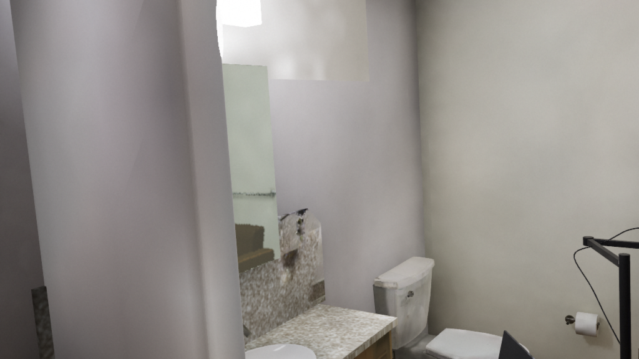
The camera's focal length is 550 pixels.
Q1. How far back from the lens is the spot at pixel [626, 239]?
A1. The z-distance from the camera to the spot at pixel [626, 239] is 286 cm.

Q2. What's the distance to the spot at pixel [543, 285] from the camera position?
A2. The spot at pixel [543, 285] has a depth from the camera of 313 cm.

Q3. How far are the spot at pixel [593, 326] and the spot at pixel [465, 349] from each other?
A3. The Euclidean distance from the spot at pixel [593, 326] to the spot at pixel [465, 349] measures 69 cm.

Q4. What's the distance to the spot at pixel [593, 326] from the camera position?
A4. Relative to the camera, the spot at pixel [593, 326] sits at a depth of 289 cm.

Q5. What is the distance between the camera and the toilet paper roll @ [592, 328]?
A5. The toilet paper roll @ [592, 328] is at a depth of 290 cm.

